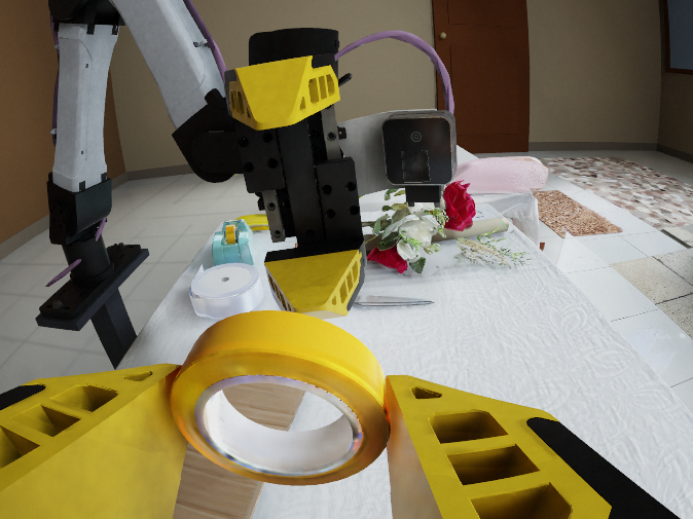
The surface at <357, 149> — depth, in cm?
Roughly 23.4 cm from the viewpoint.

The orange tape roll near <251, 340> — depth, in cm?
Roughly 6.5 cm from the viewpoint.

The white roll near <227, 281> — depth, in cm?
Roughly 41.5 cm from the viewpoint.

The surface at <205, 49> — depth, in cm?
Roughly 28.0 cm from the viewpoint.

